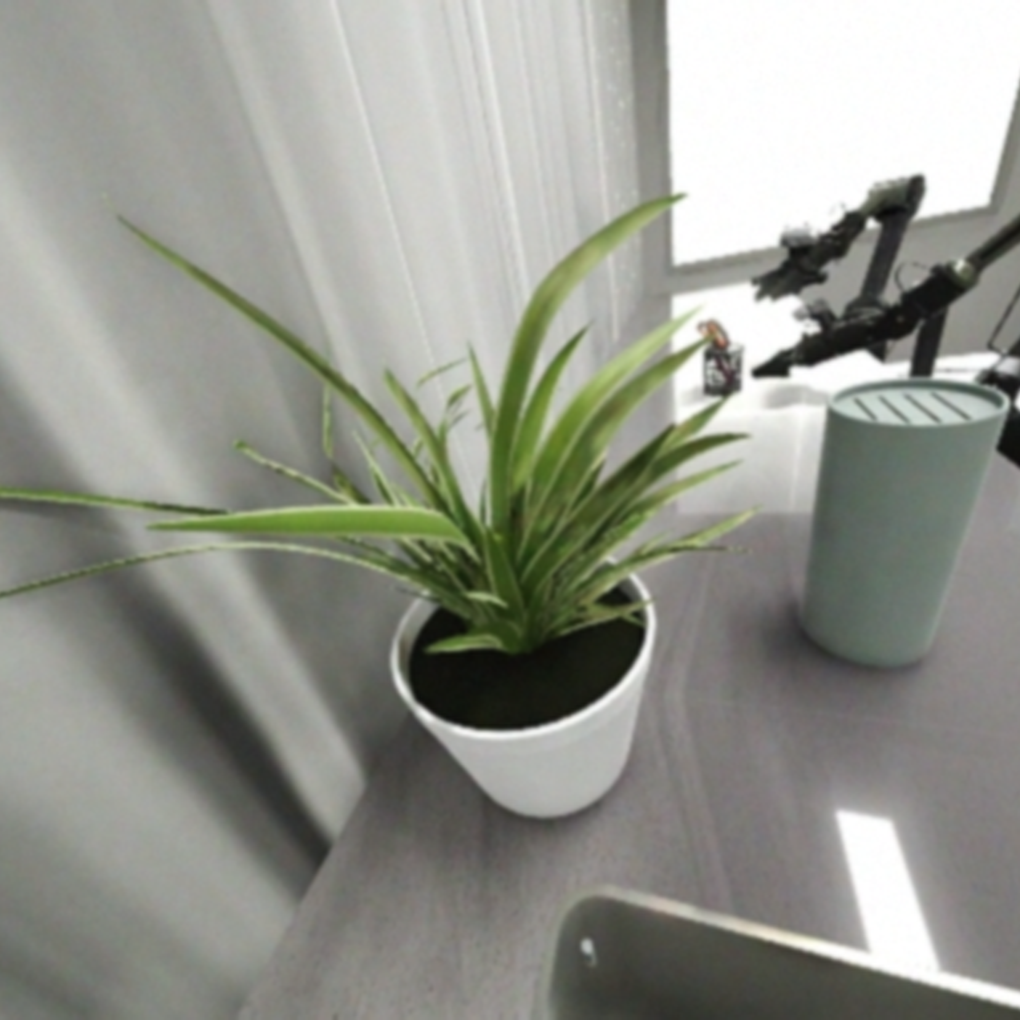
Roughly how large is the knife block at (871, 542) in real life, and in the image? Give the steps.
Physical size ≈ 23.6 cm
Edge pixels: (835, 653), (927, 377)
Size in the image = sqrt((927 - 835)^2 + (653 - 377)^2) = 291 px
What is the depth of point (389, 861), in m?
0.335
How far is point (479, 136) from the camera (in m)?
0.601
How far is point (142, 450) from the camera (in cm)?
24.2
